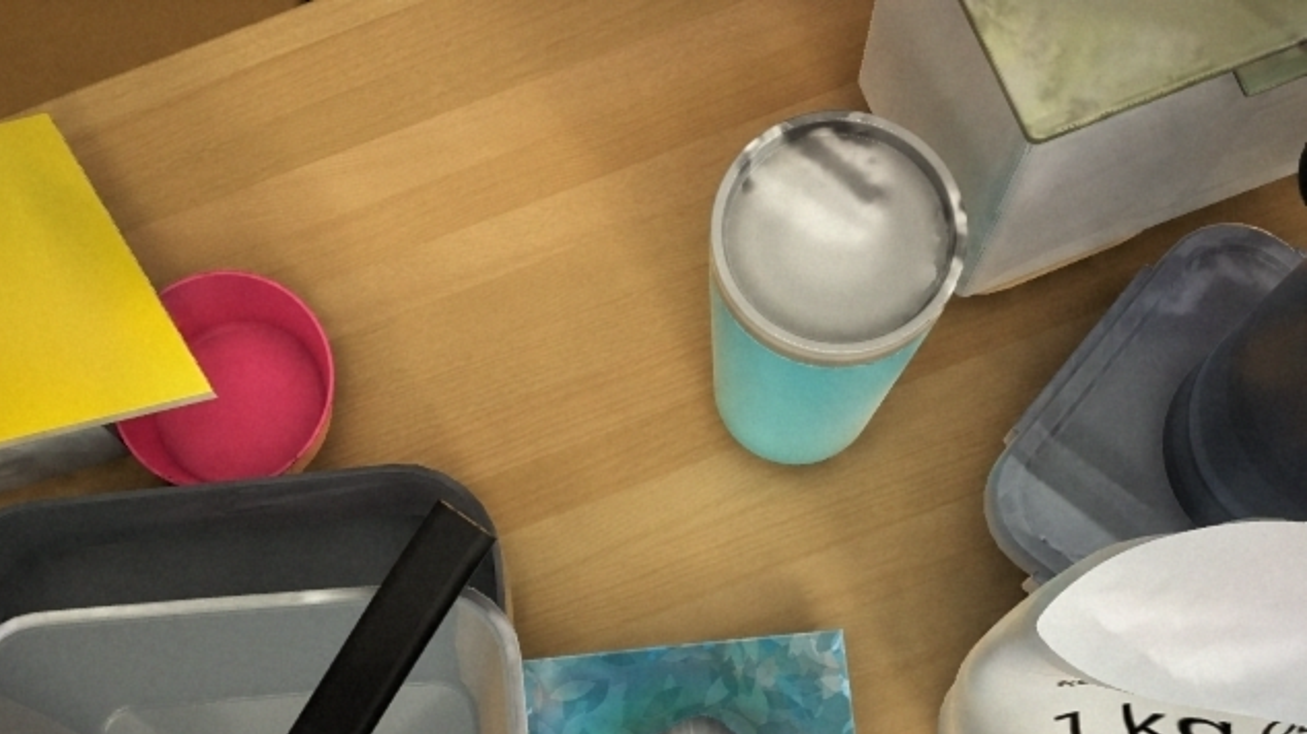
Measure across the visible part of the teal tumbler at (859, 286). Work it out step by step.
Real size ≈ 7.8 cm
Edges: (709, 286), (956, 286)
Size in the image = 956 − 709 = 247 px
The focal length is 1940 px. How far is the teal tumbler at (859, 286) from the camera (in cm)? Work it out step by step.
Depth = focal length × real size / size in the image = 1940 × 7.8 / 247 = 61.3 cm
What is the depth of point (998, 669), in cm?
54.6
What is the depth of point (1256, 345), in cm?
60.8
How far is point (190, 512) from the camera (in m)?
0.783
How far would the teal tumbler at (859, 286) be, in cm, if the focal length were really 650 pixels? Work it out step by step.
Depth = focal length × real size / size in the image = 650 × 7.8 / 247 = 20.5 cm
